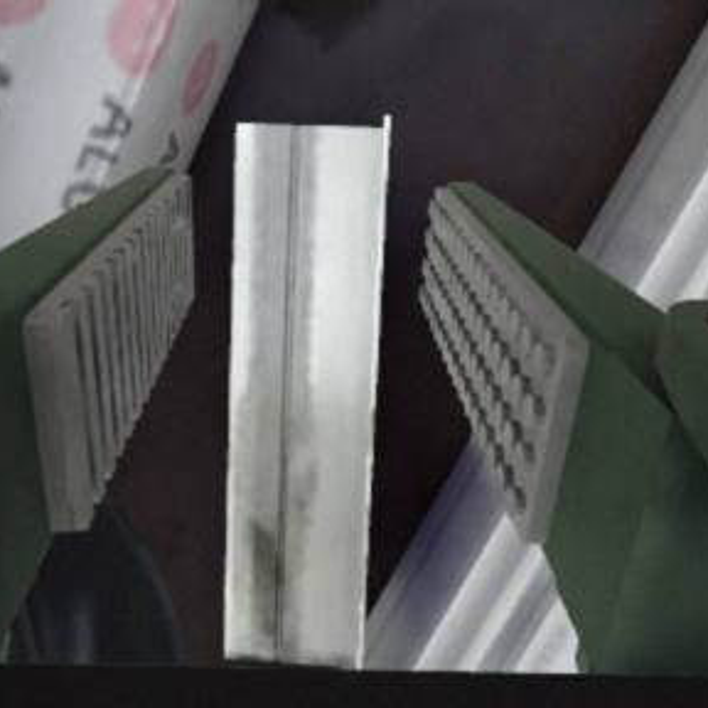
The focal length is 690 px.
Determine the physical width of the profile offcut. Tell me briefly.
To grasp the profile offcut, the gripper must open about 1.2 inches.
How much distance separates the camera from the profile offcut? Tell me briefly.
The profile offcut sits 5.6 inches from the camera.
